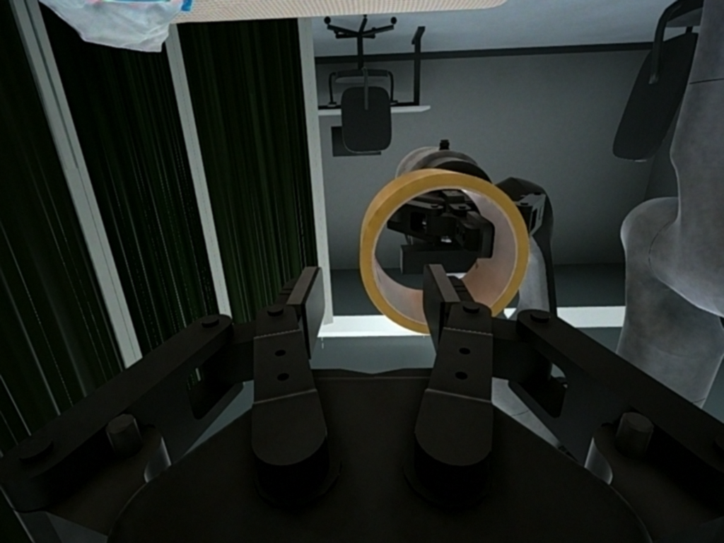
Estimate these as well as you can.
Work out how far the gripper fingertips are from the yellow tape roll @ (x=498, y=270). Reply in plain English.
About 0.089 m from the yellow tape roll @ (x=498, y=270).
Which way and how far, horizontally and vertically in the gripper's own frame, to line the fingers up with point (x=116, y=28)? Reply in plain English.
To line the gripper up with point (x=116, y=28) in its own frame, it should move 0.249 m left and 0.149 m up.
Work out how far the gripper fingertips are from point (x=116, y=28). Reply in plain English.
About 0.394 m from point (x=116, y=28).
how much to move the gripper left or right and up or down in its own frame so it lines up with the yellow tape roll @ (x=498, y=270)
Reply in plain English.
To center the yellow tape roll @ (x=498, y=270) on the tool axis, the gripper moves 0.071 m right and 0.012 m down.
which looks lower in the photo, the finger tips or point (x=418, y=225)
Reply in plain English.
The finger tips are lower in the photo.
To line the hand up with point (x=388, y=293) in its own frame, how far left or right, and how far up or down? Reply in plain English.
To center point (x=388, y=293) on the tool axis, the gripper moves 0.009 m right and 0.025 m down.
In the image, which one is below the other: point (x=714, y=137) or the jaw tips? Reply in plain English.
In the image, the jaw tips are below point (x=714, y=137).
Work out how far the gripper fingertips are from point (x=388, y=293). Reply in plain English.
About 0.056 m from point (x=388, y=293).
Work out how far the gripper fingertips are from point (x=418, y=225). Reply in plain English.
About 0.138 m from point (x=418, y=225).
